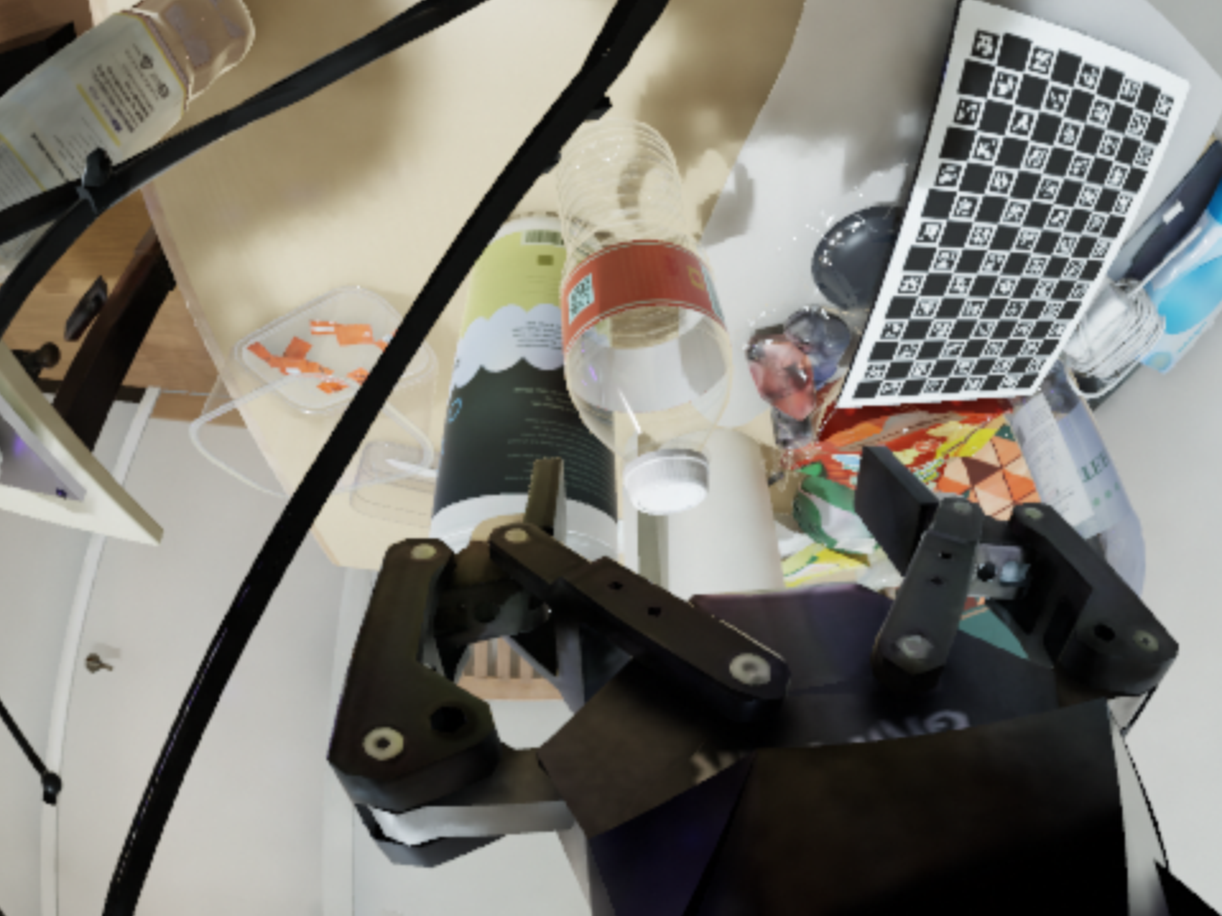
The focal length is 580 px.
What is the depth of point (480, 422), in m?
0.243
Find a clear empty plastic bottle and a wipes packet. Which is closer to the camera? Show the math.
Clear empty plastic bottle: pixel (626, 335), depth ≈ 19.5 cm
Wipes packet: pixel (1210, 256), depth ≈ 28.9 cm
Comparison: 19.5 < 28.9
Closer: clear empty plastic bottle
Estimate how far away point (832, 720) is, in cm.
6.8
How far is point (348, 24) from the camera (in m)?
0.220
